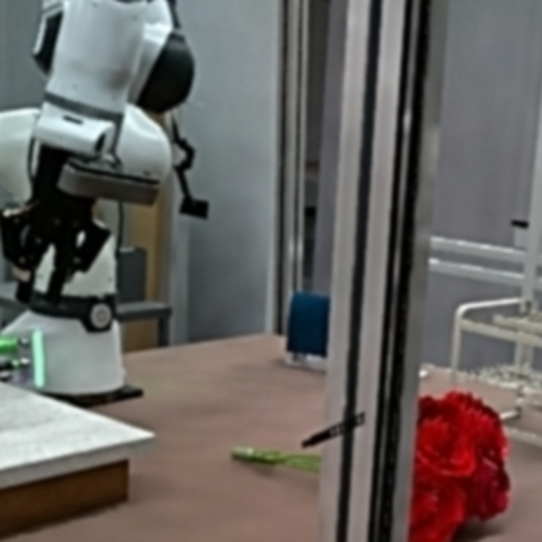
The range from the camera to the white rack at (x=528, y=319) is 5.8 ft.
Weighing pixel (x=73, y=362) against pixel (x=430, y=168) for camera distance, the nearer is pixel (x=430, y=168).
Ranking pixel (x=57, y=435) and pixel (x=124, y=140) by depth, the farther comes out as pixel (x=124, y=140).
Going straight from the white rack at (x=528, y=319) to pixel (x=368, y=100) covers 3.8 ft.
Pixel (x=368, y=100) sits 2.1 ft from the camera.
